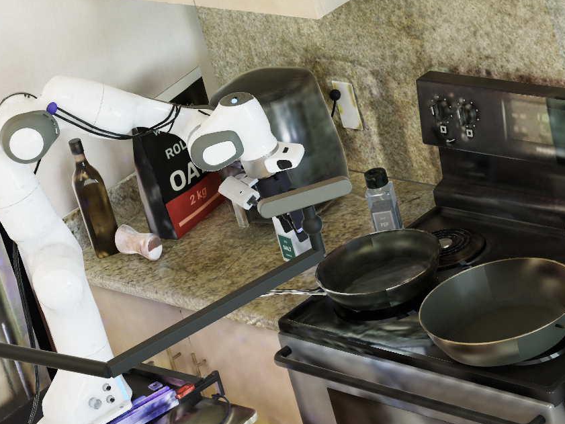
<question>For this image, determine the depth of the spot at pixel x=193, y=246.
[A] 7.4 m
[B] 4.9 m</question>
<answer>B</answer>
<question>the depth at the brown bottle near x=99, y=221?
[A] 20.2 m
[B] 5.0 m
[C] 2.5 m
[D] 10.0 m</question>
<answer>B</answer>
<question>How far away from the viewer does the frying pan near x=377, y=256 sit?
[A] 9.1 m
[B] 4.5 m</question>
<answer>B</answer>
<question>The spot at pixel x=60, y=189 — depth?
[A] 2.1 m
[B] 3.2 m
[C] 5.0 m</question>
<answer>C</answer>
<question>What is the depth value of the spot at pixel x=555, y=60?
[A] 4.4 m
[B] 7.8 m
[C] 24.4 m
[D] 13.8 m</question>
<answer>A</answer>
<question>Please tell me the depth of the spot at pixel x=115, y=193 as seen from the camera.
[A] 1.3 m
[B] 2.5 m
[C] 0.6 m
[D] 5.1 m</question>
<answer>D</answer>
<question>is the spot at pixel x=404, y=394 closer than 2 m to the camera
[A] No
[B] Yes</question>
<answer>A</answer>
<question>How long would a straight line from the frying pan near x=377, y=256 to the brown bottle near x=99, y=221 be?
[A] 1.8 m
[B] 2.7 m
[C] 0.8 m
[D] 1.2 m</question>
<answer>C</answer>
